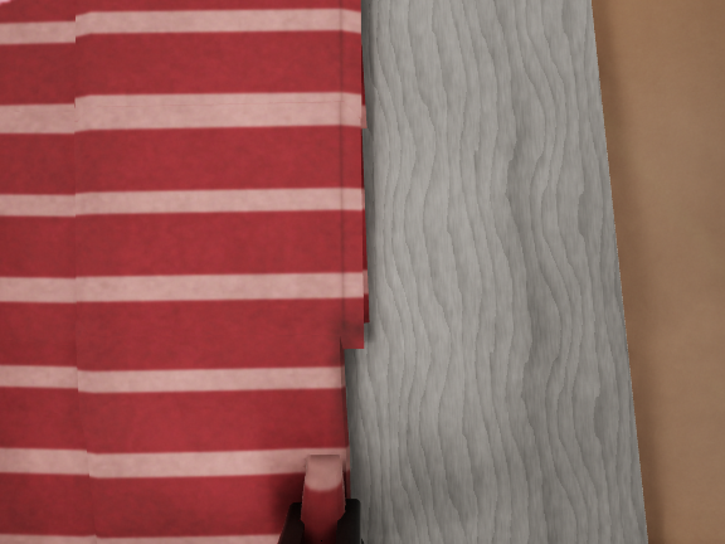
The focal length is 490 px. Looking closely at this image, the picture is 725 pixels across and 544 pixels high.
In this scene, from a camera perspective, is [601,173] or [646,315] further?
[646,315]

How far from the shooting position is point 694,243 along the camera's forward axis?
232 mm

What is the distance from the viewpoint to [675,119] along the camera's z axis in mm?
233

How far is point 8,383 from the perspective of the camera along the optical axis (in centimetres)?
15.1

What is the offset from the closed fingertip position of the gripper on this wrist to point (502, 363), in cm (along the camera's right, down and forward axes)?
(5.6, -5.1, 0.6)

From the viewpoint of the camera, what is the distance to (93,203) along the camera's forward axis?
0.148 meters

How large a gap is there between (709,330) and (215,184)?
22.8 cm

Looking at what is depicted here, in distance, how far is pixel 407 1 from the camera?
158 mm

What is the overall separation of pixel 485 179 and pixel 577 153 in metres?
0.030

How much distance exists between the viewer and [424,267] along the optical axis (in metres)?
0.157

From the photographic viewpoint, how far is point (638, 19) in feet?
0.765

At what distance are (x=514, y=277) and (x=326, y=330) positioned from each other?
6.2 centimetres

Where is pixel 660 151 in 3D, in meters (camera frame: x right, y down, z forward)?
(0.139, -0.056, 0.233)

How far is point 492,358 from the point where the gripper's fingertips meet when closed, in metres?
0.075

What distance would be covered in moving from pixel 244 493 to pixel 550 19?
0.580 feet

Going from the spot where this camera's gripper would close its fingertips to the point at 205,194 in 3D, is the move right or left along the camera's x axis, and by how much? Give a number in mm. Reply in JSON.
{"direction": "left", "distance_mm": 36}

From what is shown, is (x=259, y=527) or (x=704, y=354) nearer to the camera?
(x=259, y=527)

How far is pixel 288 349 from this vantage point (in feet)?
0.486

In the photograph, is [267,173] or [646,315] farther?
[646,315]

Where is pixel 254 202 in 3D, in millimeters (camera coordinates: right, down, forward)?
(-33, -21, 148)

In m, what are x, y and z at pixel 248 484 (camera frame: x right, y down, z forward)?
(-0.035, 0.065, 0.150)

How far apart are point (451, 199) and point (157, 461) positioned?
122mm

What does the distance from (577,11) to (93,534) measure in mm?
224

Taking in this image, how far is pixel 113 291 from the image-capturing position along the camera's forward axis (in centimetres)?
14.8
